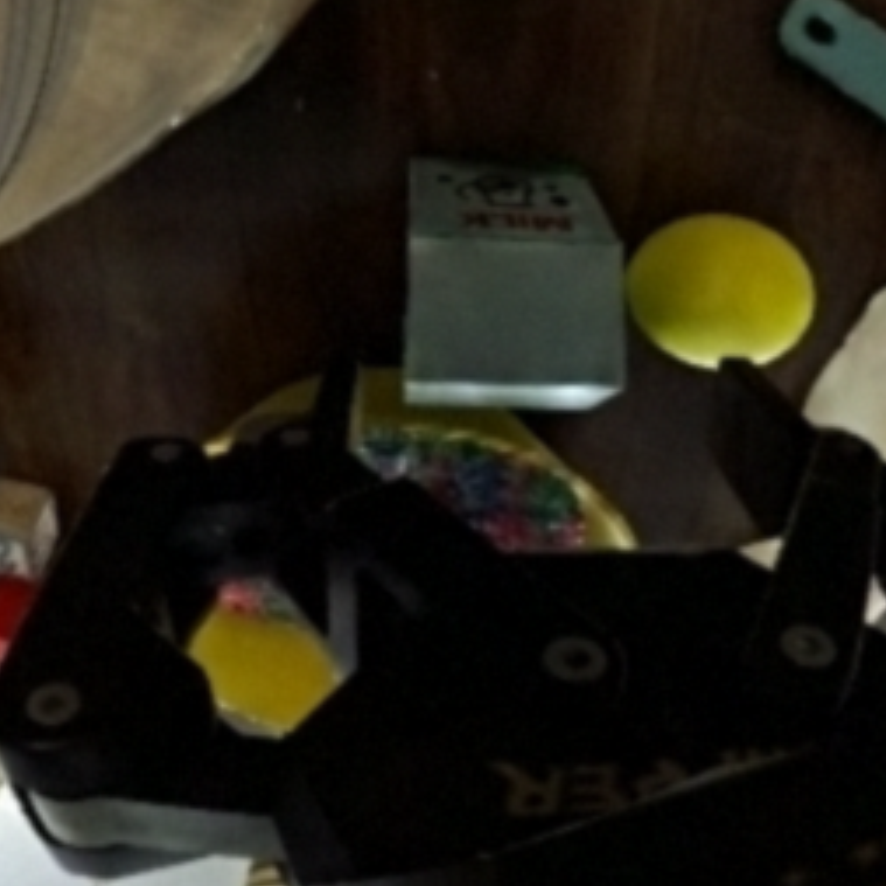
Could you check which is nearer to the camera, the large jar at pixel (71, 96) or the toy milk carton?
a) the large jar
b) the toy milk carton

a

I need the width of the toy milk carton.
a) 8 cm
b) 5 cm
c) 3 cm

b

